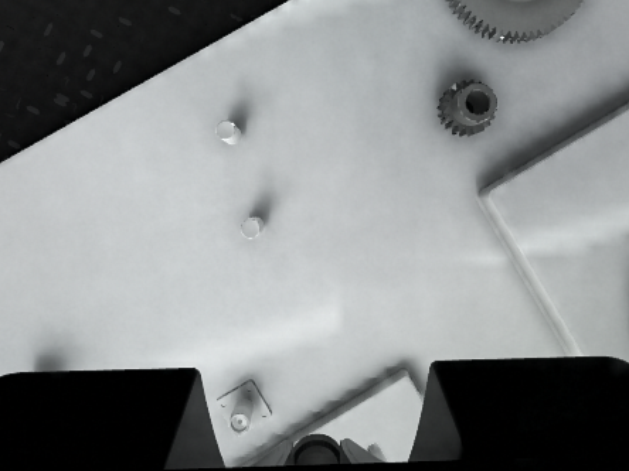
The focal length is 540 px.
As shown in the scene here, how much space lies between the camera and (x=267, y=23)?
0.223 meters

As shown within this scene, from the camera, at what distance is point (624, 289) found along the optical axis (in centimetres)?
21.8

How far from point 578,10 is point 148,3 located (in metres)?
0.188

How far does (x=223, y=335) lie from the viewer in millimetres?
233

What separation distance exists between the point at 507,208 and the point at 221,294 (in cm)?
12.3

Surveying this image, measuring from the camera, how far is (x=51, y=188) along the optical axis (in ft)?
0.748

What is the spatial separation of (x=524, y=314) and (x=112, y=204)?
0.181 metres

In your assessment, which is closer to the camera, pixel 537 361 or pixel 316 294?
pixel 537 361

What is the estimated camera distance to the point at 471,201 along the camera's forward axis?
9.02 inches

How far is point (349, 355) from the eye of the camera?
9.20 inches

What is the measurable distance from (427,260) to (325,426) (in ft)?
0.261

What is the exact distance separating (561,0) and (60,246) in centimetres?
23.3

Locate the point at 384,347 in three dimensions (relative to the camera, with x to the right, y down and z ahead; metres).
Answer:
(0.030, 0.047, 0.233)

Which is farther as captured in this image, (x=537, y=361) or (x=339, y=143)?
(x=339, y=143)

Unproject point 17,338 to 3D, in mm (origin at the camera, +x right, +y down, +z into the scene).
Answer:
(-123, 42, 232)

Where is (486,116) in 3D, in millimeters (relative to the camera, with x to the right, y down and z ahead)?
(68, -47, 206)

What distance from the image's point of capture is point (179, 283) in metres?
0.231

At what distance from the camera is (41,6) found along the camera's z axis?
0.751ft

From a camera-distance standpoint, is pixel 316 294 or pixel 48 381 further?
pixel 316 294

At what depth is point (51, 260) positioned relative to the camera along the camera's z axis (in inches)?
9.06

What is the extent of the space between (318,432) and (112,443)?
19.5cm
